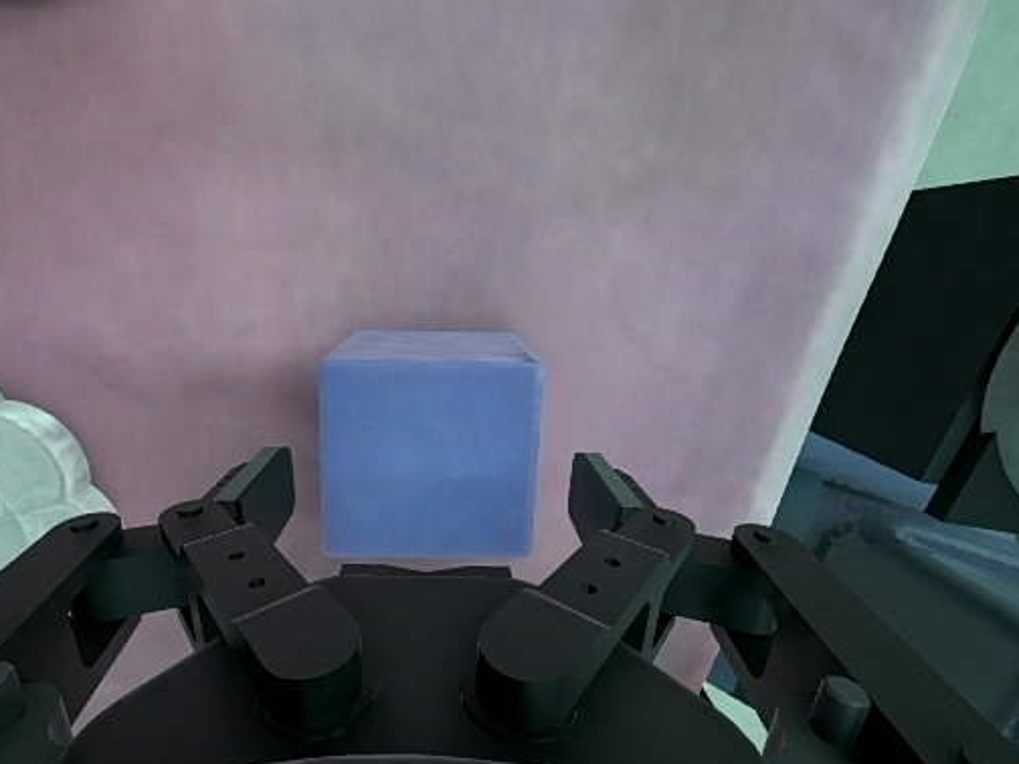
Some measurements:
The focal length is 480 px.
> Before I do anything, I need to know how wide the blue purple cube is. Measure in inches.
2.8 in wide.
